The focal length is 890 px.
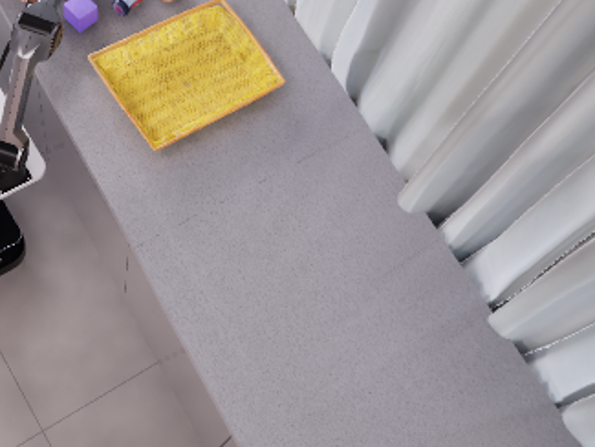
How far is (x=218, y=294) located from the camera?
1.992m

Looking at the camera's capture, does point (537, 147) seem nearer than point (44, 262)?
Yes

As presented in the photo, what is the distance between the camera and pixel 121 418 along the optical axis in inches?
105.37

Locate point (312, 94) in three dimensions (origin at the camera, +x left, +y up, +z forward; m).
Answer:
(-0.036, 0.322, 2.217)

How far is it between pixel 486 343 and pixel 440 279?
17.3 centimetres

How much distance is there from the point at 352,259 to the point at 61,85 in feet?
2.646

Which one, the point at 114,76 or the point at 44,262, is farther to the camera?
the point at 44,262

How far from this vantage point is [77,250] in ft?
9.269

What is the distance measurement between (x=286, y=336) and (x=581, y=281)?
0.637 metres

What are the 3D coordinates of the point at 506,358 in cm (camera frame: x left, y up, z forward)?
(-46.6, -30.0, 207.6)

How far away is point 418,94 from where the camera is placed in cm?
202.5

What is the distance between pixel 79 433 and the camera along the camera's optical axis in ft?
8.652

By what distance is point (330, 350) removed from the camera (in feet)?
6.558

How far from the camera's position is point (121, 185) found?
80.06 inches

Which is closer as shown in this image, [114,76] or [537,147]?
[537,147]

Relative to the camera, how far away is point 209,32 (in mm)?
2213

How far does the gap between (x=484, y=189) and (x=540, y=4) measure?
1.665 feet
